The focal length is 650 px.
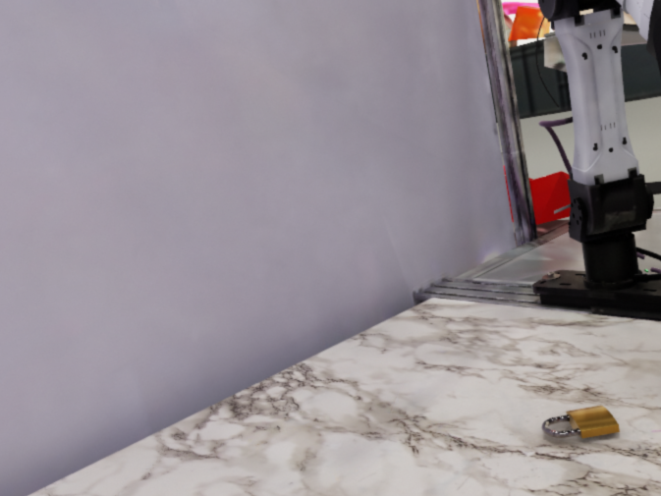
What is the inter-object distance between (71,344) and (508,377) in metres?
0.474

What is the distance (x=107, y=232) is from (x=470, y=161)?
2.195ft

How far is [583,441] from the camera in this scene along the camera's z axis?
21.37 inches

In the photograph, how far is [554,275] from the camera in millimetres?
903

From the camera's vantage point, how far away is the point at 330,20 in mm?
941

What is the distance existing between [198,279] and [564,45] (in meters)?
0.520

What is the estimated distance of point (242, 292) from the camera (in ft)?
2.795

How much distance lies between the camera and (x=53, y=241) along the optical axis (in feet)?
2.285

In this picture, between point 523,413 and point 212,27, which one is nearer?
point 523,413

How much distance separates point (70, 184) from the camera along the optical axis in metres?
0.706

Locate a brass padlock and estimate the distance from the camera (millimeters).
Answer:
(590,419), 549 millimeters

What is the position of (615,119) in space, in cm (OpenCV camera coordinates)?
(32.6, -14.8, 74.3)

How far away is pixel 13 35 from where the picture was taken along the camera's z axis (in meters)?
0.663

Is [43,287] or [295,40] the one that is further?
[295,40]

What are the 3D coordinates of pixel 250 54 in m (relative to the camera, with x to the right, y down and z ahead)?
(-0.106, -0.258, 0.855)

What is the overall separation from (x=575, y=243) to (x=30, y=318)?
89.2 centimetres

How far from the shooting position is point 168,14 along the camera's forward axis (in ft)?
2.549

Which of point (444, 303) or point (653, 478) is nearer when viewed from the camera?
point (653, 478)
